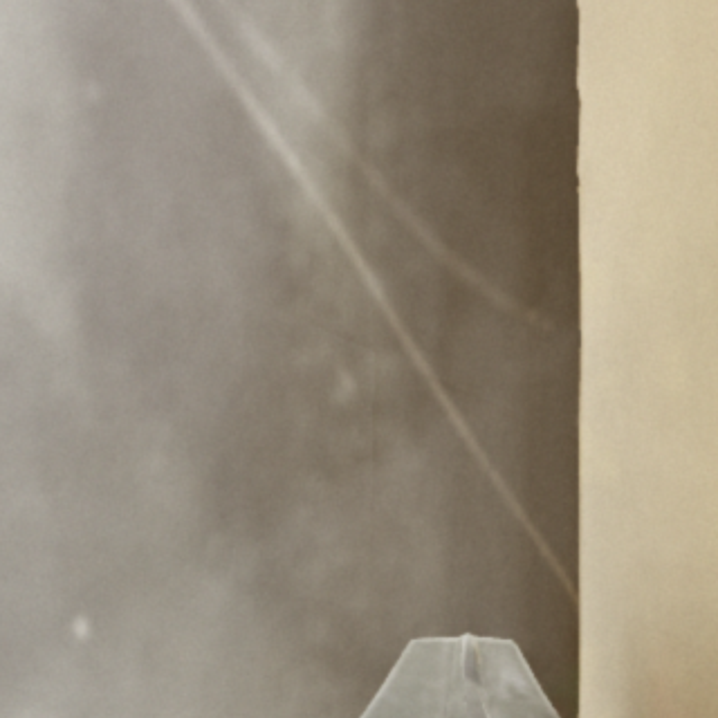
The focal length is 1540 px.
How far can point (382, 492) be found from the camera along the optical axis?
0.17 metres

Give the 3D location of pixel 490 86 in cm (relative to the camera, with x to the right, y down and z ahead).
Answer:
(1.4, -2.9, 16.5)

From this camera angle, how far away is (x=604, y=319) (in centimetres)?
13.4

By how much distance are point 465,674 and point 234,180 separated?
0.05 m

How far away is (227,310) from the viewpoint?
14.6 centimetres

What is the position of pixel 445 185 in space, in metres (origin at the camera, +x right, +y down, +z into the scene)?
(0.009, -0.019, 0.164)

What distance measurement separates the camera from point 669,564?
0.12 metres

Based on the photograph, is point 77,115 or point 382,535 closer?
point 77,115

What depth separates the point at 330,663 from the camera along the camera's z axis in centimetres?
17.3

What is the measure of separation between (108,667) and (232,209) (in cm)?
4.5

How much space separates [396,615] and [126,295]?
6.1cm

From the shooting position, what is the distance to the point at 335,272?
15.6 centimetres

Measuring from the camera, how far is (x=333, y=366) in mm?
159

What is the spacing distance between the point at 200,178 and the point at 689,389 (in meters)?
0.05

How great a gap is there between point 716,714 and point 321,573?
0.208 ft

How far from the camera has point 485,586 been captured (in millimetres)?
192

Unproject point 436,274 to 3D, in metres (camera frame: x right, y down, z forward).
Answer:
(0.008, -0.009, 0.168)

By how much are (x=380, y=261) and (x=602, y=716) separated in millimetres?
51

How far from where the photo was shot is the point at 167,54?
0.435ft
